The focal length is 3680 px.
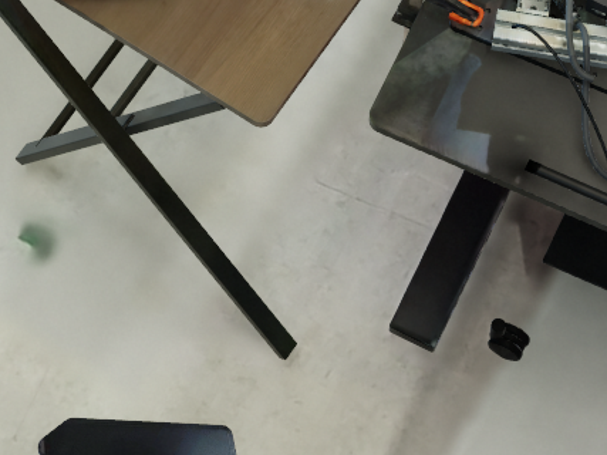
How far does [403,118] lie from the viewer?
4487mm

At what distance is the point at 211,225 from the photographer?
523.2 cm

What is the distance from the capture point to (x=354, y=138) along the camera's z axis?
207.93 inches

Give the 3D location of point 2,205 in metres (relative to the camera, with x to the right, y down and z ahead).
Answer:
(-0.429, -0.031, 5.240)

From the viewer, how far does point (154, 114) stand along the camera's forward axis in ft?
15.62

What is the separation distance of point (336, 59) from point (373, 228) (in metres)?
0.27

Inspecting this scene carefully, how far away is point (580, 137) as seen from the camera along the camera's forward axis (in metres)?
4.48

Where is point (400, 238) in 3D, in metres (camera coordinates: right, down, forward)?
(0.137, 0.015, 5.229)

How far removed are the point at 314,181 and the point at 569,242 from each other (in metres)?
0.39

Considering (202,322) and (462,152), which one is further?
(202,322)

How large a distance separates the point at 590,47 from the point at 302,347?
2.864 ft

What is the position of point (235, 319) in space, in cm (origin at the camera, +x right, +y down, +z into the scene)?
(-9.6, 12.9, 518.3)

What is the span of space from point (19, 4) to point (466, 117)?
600 millimetres

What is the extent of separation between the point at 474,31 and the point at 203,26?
336 millimetres

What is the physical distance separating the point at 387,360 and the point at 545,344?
8.78 inches

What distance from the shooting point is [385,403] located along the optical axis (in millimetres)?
5142

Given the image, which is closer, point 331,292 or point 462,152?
point 462,152

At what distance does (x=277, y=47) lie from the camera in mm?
4555

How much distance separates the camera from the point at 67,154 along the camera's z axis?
5268 millimetres

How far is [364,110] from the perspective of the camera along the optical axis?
5297 millimetres
